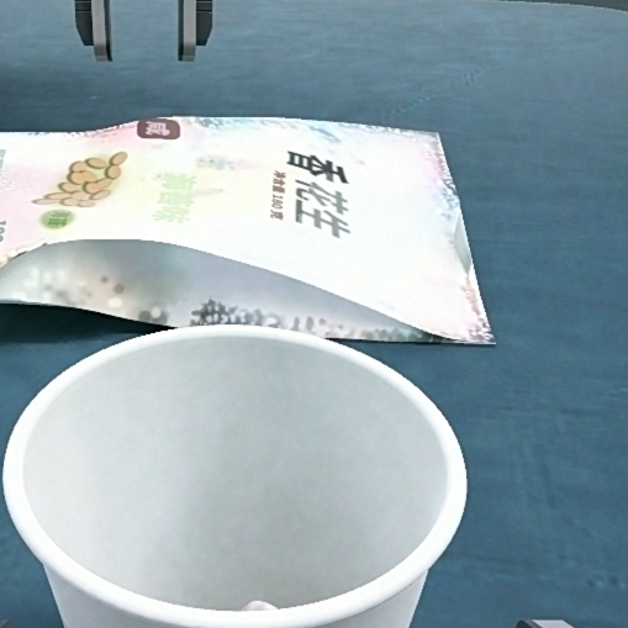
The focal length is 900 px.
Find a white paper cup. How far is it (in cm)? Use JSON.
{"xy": [164, 532], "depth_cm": 19.4}
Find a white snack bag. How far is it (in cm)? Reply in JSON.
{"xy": [52, 220], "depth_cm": 31.6}
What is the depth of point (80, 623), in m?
0.137
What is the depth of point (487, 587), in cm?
23.3
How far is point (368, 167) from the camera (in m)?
0.372
